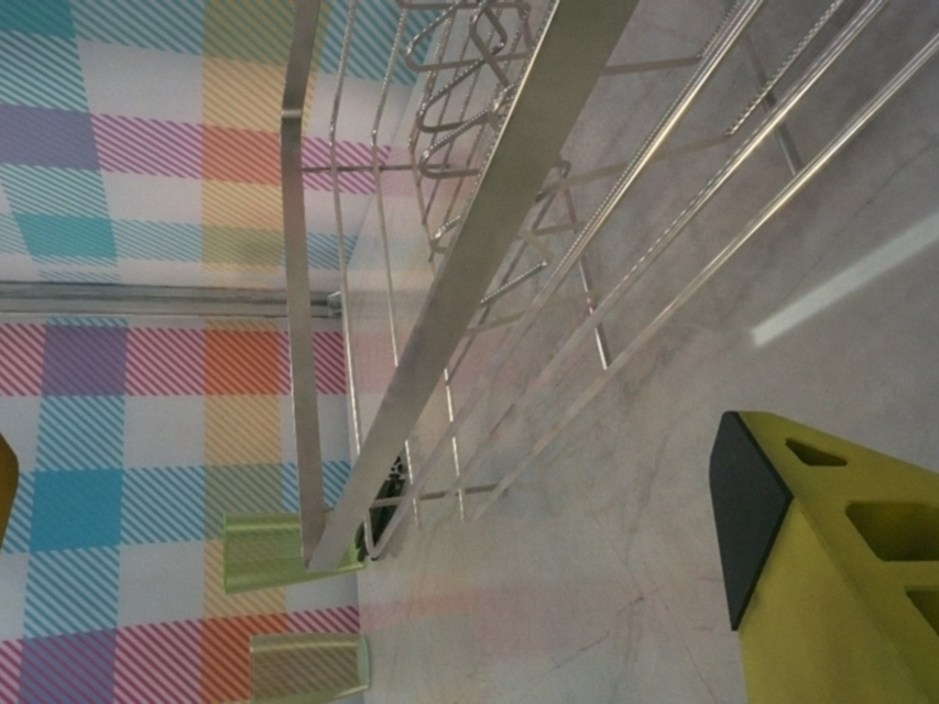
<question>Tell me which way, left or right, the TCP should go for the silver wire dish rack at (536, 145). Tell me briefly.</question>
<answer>Right.</answer>
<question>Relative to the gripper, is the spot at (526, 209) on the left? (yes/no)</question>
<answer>no</answer>
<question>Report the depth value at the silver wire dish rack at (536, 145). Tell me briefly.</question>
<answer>Maybe 0.152 meters.</answer>
